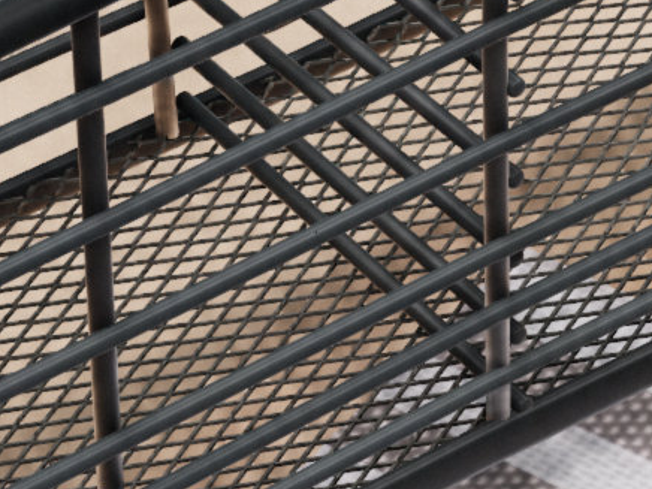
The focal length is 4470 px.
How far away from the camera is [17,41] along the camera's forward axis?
0.458 metres

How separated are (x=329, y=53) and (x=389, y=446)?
0.295 feet

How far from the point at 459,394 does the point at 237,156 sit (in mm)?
63

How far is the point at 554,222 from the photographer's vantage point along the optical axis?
21.03 inches

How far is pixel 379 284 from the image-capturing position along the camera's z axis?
0.568 m

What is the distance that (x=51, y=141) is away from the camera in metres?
0.648

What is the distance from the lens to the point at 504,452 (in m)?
0.552

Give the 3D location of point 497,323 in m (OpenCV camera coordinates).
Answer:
(0.021, 0.010, 0.537)

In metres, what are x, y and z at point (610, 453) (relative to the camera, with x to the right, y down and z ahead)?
(0.038, 0.028, 0.595)

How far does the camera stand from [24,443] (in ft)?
1.806

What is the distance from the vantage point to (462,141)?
0.533 m

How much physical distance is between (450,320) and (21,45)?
0.123 m

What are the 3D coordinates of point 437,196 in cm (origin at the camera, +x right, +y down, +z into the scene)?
(1.4, -0.6, 54.5)

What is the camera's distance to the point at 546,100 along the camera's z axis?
60.2 centimetres

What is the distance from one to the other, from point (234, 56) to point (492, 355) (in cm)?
13.0

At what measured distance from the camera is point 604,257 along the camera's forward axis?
544 millimetres
